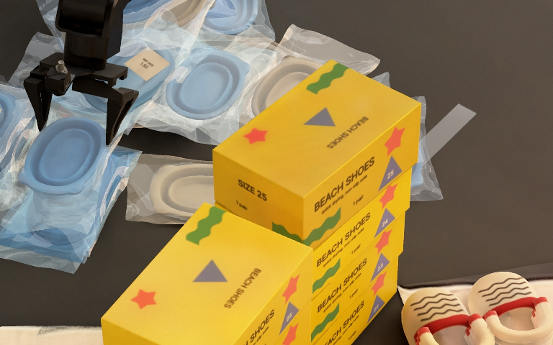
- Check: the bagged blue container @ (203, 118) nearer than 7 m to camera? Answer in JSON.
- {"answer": true}
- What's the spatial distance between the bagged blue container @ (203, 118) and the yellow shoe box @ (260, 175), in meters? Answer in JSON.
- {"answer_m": 0.48}
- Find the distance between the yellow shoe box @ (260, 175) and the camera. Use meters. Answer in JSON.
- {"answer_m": 2.36}
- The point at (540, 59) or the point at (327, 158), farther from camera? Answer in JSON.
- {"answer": "point at (540, 59)"}
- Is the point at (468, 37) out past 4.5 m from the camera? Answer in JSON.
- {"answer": false}
